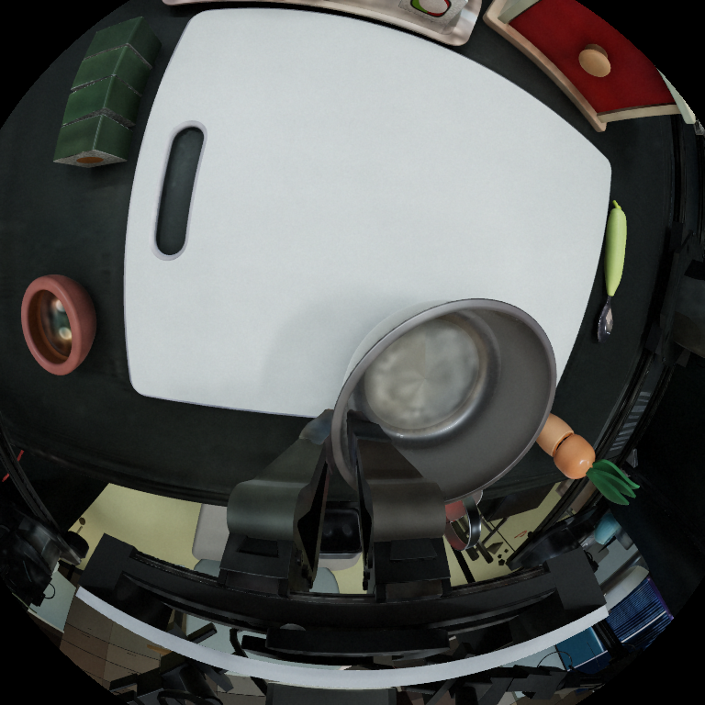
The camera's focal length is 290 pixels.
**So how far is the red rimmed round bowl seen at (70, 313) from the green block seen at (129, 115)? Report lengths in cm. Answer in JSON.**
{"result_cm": 12.5}

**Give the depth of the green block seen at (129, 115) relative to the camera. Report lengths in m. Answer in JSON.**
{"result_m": 0.091}

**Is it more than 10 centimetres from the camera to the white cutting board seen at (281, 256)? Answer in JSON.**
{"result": true}

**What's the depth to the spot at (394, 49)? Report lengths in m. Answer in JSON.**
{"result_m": 0.105}

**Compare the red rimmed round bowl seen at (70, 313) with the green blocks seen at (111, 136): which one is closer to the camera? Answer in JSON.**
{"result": "green blocks"}

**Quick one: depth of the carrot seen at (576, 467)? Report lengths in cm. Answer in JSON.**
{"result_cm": 19.1}

